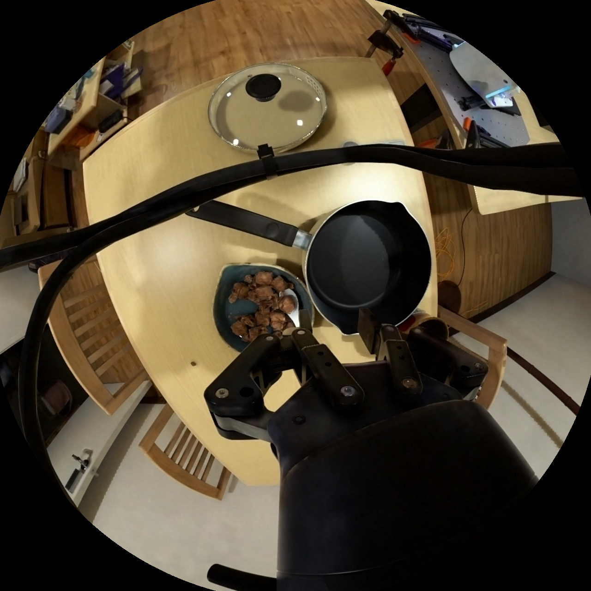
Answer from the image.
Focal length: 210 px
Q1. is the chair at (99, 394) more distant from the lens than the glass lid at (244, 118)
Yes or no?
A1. Yes.

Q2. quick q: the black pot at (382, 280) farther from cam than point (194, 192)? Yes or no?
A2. Yes.

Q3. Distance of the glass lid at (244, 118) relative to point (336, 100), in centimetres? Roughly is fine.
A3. Roughly 18 centimetres.

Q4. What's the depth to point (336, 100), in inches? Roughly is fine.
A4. 11 inches or so.

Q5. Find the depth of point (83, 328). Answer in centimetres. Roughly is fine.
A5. About 39 centimetres from the camera.

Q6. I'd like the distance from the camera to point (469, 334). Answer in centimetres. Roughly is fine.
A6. Somewhere near 48 centimetres.

